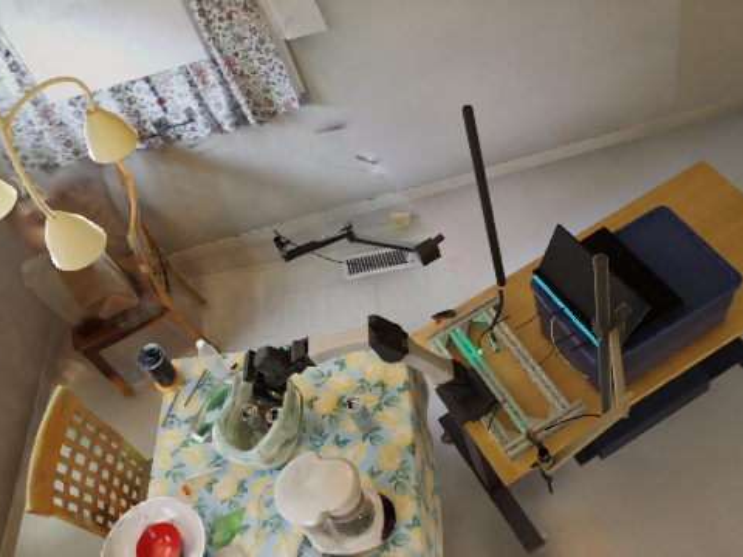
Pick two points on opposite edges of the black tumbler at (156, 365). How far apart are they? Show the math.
True size ≈ 18.8 cm
Endpoints: (141, 348), (177, 388)
Apparent size = √((177 − 141)² + (388 − 348)²) = 54 px
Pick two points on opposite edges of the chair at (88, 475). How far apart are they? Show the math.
True size ≈ 37.2 cm
Endpoints: (72, 524), (106, 422)
Apparent size = √((106 − 72)² + (524 − 422)²) = 108 px
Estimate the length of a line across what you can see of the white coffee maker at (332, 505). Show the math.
True size ≈ 21.9 cm
Endpoints: (305, 533), (360, 478)
Apparent size = √((360 − 305)² + (533 − 478)²) = 78 px
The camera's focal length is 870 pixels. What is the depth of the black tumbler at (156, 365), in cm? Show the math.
Depth = focal length × true size / apparent size = 870 × 18.8 / 54 = 302.9 cm
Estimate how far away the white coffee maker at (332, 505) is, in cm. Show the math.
Depth = focal length × true size / apparent size = 870 × 21.9 / 78 = 244.3 cm
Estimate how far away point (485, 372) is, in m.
2.688
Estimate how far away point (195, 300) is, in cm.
417.8
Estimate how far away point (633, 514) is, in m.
3.194
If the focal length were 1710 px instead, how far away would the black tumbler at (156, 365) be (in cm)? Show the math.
Depth = focal length × true size / apparent size = 1710 × 18.8 / 54 = 595.3 cm
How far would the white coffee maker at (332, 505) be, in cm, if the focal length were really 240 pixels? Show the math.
Depth = focal length × true size / apparent size = 240 × 21.9 / 78 = 67.4 cm
